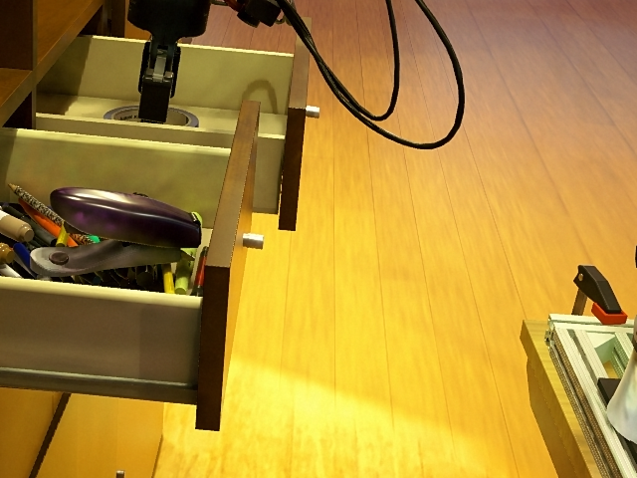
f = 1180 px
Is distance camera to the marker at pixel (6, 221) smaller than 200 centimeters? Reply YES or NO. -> YES
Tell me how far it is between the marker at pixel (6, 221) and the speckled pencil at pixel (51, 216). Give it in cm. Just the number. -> 4.4
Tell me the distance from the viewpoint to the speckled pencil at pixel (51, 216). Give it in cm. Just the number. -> 98.7
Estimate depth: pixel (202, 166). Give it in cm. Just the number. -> 103.8
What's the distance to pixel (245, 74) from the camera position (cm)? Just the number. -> 136.6
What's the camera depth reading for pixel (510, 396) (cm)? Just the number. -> 274.6
